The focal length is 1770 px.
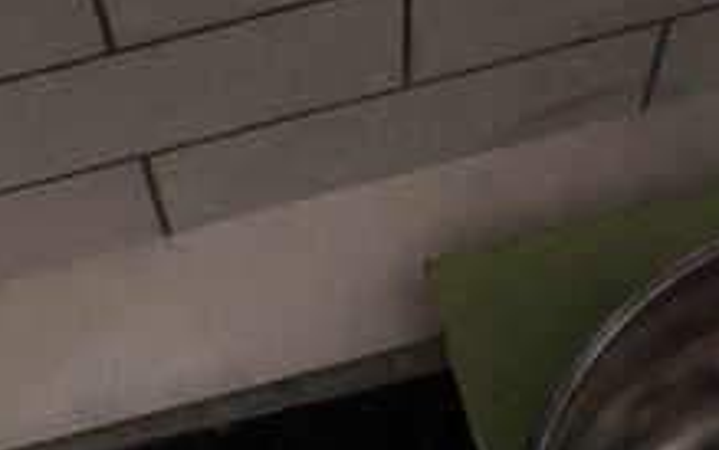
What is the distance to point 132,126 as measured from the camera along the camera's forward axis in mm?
311

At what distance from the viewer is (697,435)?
32.2cm

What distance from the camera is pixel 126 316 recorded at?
1.138 feet

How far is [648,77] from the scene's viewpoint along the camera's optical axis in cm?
35.0

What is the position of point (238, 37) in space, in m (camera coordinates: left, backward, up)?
(0.020, -0.294, 0.031)

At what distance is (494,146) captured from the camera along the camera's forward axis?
0.36 m

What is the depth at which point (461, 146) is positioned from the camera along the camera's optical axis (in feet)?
1.16

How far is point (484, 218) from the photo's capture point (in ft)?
1.16

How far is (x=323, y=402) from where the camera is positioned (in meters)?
0.33

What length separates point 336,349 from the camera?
0.34 m
